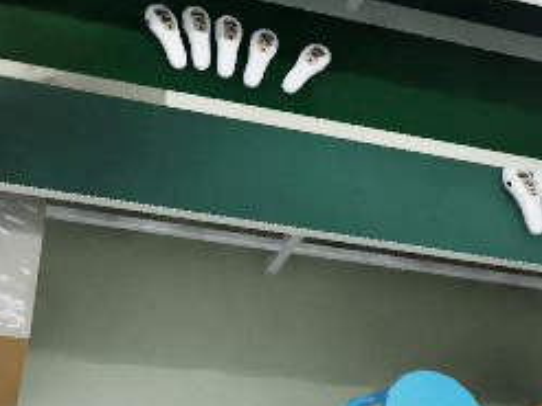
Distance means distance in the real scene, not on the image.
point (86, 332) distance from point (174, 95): 82 cm
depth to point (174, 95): 173 cm
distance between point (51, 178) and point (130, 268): 83 cm
